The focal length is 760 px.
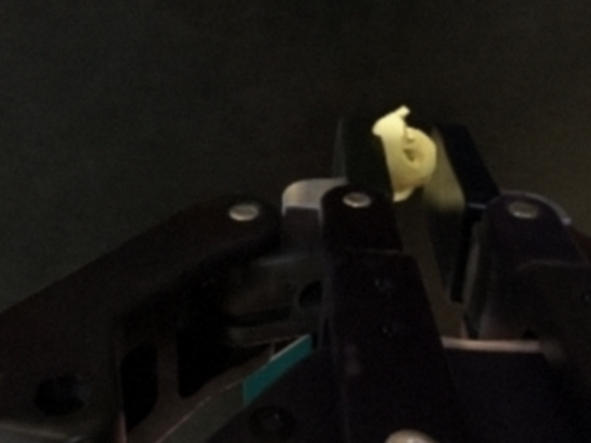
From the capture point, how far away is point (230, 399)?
23.3 cm

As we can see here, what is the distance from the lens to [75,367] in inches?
3.33

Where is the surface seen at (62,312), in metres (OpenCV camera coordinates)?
(-0.028, 0.011, 0.092)

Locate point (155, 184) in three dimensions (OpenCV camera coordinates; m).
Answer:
(-0.036, -0.010, 0.198)

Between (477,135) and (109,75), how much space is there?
0.307ft

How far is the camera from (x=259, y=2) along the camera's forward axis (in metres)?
0.176

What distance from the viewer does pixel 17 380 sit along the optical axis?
82mm

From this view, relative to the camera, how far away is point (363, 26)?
0.589ft

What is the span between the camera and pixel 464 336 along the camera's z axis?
0.134m

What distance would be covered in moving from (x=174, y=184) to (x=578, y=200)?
10.7 centimetres

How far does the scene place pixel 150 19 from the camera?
6.98 inches

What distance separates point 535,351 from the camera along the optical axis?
0.319 feet

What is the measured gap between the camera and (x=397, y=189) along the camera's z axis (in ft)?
0.549

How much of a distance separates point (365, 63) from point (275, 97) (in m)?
0.024

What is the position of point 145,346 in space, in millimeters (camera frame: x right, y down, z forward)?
(-20, 17, 103)
